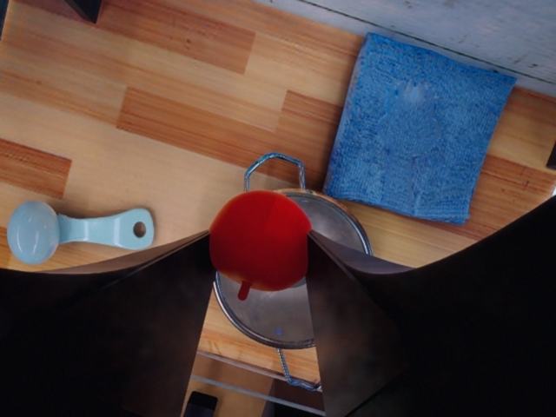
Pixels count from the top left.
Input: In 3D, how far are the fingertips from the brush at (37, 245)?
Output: ~14.1 cm
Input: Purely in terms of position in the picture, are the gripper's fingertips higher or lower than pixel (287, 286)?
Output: higher
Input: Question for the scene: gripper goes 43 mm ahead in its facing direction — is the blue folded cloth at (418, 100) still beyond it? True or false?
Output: true
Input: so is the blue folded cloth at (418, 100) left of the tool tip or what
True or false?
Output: false
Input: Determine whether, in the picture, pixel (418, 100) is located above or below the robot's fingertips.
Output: above
